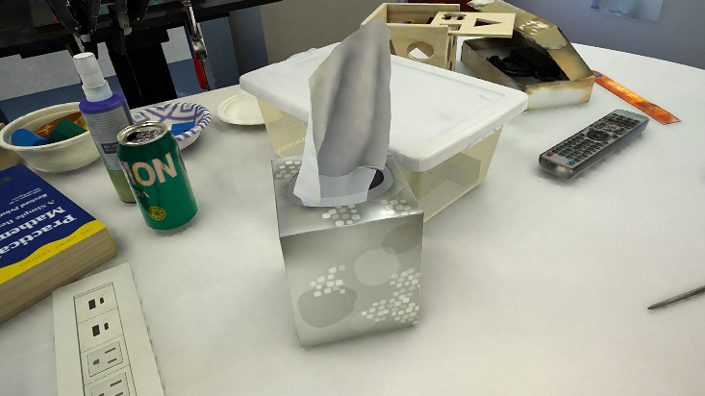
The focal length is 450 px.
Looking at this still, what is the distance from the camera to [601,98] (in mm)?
770

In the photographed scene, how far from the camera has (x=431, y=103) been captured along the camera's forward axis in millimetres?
516

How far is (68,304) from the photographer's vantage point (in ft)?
1.485

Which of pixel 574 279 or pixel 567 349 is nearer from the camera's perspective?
pixel 567 349

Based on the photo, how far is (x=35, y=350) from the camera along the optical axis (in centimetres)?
41.4

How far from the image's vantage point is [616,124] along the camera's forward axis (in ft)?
2.120

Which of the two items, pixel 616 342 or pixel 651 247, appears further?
pixel 651 247

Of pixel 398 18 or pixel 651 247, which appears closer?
pixel 651 247

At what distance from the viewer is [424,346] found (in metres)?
0.394

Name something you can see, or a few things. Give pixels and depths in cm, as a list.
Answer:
- green soda can (148, 163): 48.0 cm
- white power strip (124, 367): 38.9 cm
- orange packet (650, 109): 71.8 cm
- white bowl (38, 157): 63.3 cm
- tissue box (354, 203): 35.1 cm

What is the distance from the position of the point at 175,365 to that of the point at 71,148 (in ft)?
1.359

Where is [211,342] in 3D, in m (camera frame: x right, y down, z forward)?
(-0.129, 0.132, 0.410)

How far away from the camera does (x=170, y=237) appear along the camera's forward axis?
534 millimetres

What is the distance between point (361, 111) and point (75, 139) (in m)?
0.490

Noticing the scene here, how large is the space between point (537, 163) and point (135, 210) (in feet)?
1.777

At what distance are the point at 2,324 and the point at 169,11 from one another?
0.634m

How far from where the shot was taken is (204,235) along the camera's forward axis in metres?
0.534

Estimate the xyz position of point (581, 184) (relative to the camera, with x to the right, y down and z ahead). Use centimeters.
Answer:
(29.1, -1.8, 57.4)
